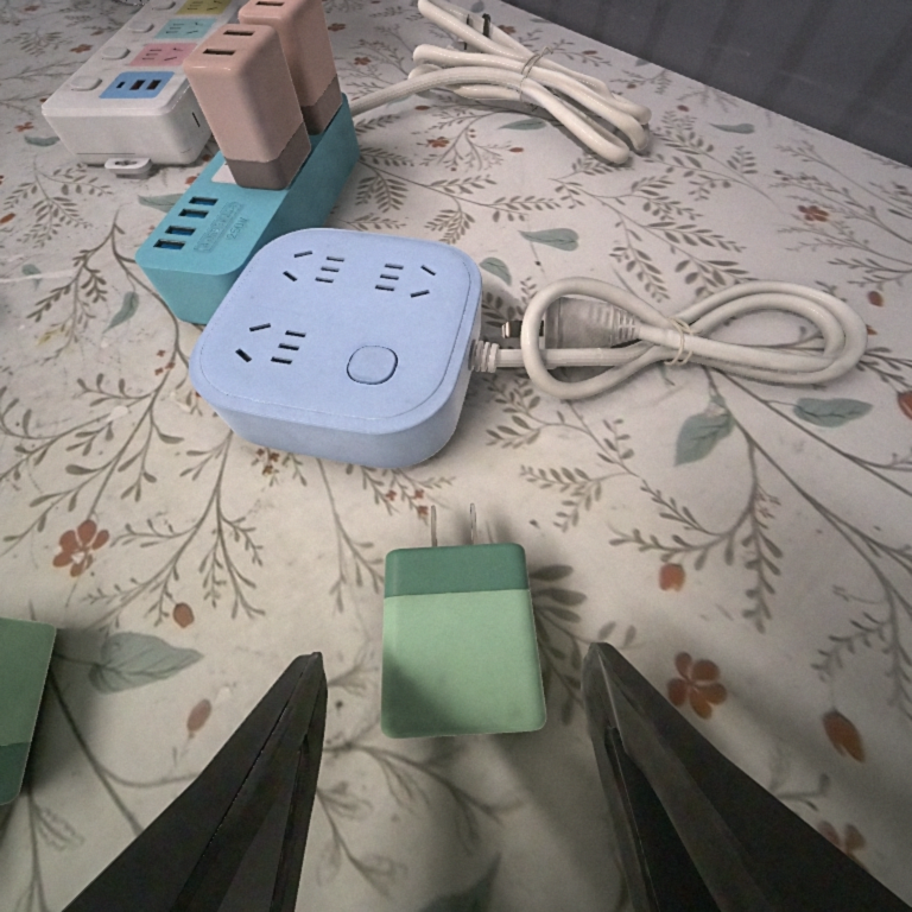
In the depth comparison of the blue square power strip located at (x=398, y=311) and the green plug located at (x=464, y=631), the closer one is the green plug.
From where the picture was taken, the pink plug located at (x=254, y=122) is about 6.7 inches away.
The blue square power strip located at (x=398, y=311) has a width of 4.3 inches.
